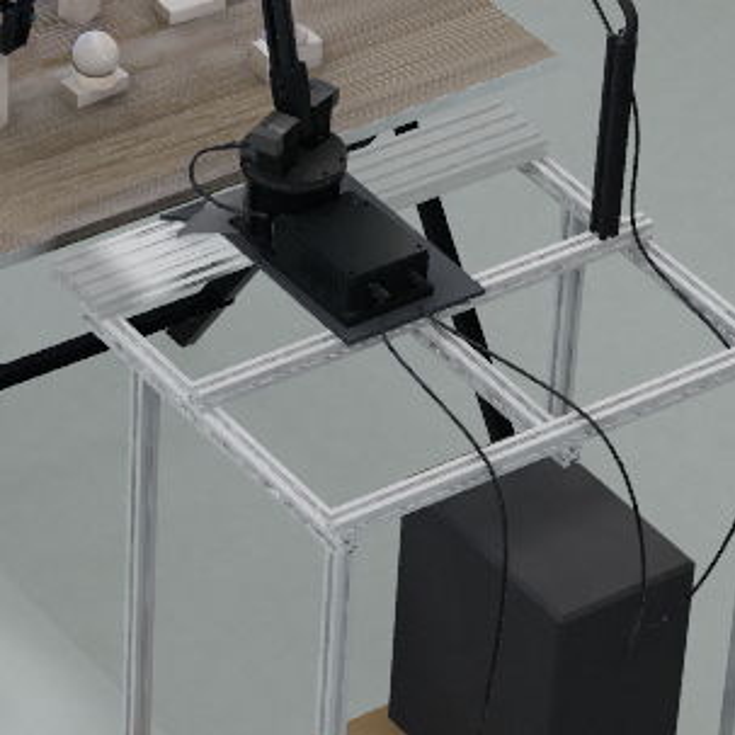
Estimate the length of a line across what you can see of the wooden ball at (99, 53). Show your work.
Real size ≈ 4.3 cm
Edges: (72, 53), (118, 53)
Size in the image = 118 - 72 = 46 px
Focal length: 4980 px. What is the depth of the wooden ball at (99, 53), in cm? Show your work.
Distance from the camera = focal length × real size / size in the image = 4980 × 4.3 / 46 = 465.5 cm
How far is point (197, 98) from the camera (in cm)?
469.0
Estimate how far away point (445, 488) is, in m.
4.26
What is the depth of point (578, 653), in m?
4.55
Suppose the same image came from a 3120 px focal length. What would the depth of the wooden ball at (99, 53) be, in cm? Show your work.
Distance from the camera = focal length × real size / size in the image = 3120 × 4.3 / 46 = 291.7 cm
